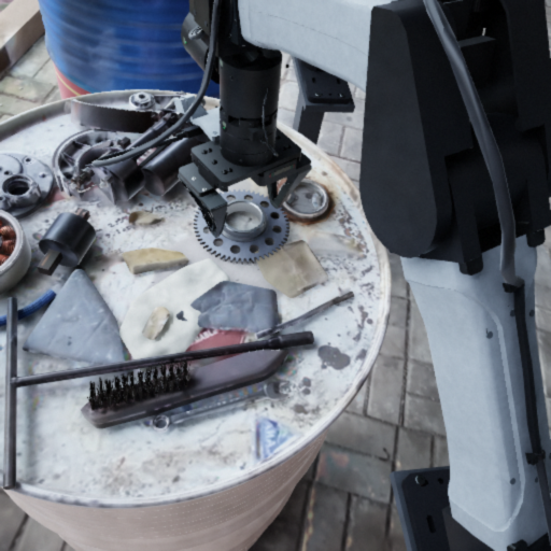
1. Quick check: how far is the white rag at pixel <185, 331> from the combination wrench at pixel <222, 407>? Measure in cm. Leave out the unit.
9.1
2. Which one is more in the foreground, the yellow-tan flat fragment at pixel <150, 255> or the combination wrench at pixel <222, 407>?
combination wrench
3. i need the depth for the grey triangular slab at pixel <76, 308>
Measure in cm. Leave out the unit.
54.9
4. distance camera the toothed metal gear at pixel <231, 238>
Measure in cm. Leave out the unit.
62.4
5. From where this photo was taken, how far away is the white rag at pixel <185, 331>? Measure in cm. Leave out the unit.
54.7
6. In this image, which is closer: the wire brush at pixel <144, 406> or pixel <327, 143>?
wire brush at pixel <144, 406>
